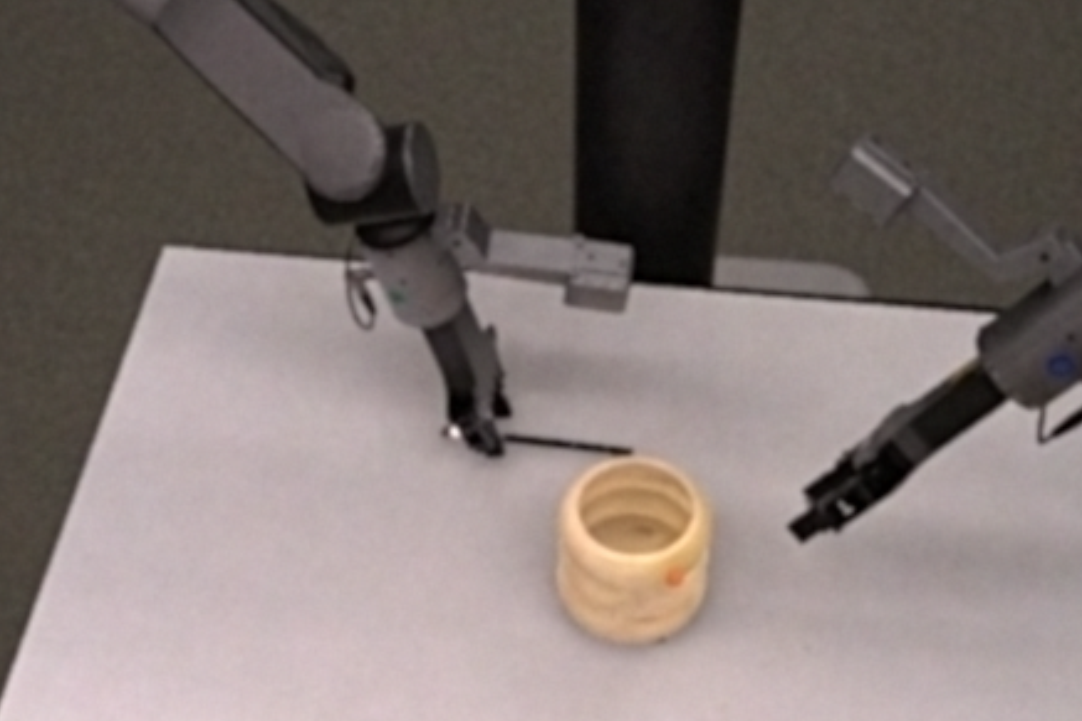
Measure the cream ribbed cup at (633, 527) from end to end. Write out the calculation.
True span ≈ 12.9 cm
Endpoints: (633, 455), (633, 641)
Span in pixels = 641 - 455 = 186 px
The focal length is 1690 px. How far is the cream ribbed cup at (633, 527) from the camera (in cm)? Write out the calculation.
Depth = focal length × true span / span in pixels = 1690 × 12.9 / 186 = 117.2 cm
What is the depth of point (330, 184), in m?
1.05
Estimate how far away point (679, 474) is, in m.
1.16
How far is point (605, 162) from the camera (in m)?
1.38
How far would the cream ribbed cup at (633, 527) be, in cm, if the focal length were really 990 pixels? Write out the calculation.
Depth = focal length × true span / span in pixels = 990 × 12.9 / 186 = 68.7 cm
